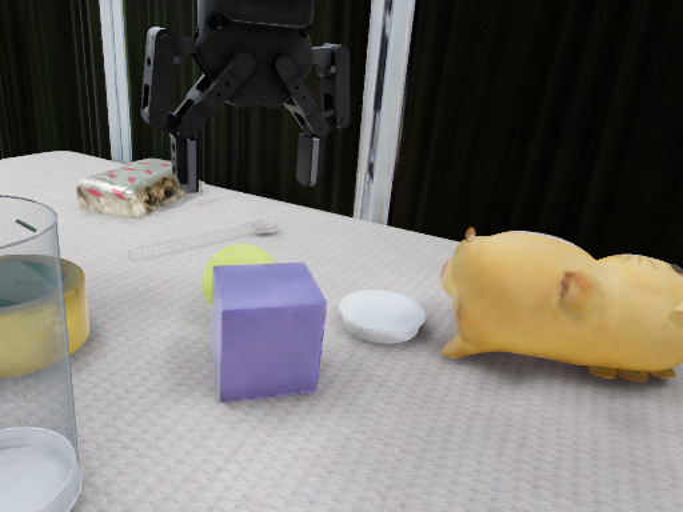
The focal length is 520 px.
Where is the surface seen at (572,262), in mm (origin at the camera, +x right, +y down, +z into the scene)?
(173, 4, 393)

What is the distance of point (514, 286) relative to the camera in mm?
386

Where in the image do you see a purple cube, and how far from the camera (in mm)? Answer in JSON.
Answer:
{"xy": [252, 352], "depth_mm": 339}

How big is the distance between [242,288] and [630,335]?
0.285 m

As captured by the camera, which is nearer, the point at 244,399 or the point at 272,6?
the point at 272,6

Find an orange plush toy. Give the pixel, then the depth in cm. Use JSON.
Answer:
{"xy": [548, 295], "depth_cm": 38.0}

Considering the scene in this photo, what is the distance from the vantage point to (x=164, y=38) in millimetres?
314

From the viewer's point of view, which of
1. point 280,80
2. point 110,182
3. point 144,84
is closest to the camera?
point 144,84

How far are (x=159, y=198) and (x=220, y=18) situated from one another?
1.330ft

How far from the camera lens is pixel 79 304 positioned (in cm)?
38.1

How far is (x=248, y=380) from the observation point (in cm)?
34.8

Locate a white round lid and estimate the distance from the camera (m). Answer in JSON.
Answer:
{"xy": [390, 308], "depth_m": 0.467}

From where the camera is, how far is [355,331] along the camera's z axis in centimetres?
44.5

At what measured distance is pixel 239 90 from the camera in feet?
1.152

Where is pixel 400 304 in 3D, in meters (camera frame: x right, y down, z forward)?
(0.054, 0.044, 0.475)

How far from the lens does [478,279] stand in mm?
403

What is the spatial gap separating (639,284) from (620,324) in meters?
0.033

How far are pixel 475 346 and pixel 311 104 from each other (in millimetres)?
226

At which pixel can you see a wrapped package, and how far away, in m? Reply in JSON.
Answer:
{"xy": [107, 192], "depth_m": 0.637}

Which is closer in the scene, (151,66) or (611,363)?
(151,66)

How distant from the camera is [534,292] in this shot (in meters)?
0.382
